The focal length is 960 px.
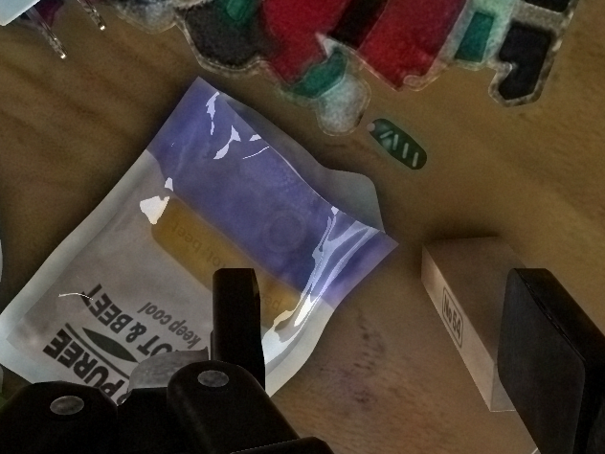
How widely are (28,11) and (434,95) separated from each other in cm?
11.5

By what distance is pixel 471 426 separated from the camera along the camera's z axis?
327 mm

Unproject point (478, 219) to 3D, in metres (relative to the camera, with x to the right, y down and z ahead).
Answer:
(0.053, -0.002, 0.298)

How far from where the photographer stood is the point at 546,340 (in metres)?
0.151

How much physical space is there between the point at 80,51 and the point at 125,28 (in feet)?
0.046

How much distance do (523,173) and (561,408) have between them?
0.157 metres

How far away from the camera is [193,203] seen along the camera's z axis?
10.35 inches

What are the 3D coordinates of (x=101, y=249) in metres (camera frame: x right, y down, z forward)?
(-0.058, 0.006, 0.273)

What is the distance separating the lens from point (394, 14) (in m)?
0.271

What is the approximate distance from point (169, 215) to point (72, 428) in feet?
0.516

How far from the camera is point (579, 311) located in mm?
152

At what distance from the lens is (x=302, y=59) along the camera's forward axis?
0.896 ft

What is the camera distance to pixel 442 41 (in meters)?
0.276

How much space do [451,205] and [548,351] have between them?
0.148 metres

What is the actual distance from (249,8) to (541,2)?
81mm

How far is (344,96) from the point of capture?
278 mm

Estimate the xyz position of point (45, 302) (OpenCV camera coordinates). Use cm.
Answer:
(-7.6, 2.2, 28.1)

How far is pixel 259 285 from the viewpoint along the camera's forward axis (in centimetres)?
27.1
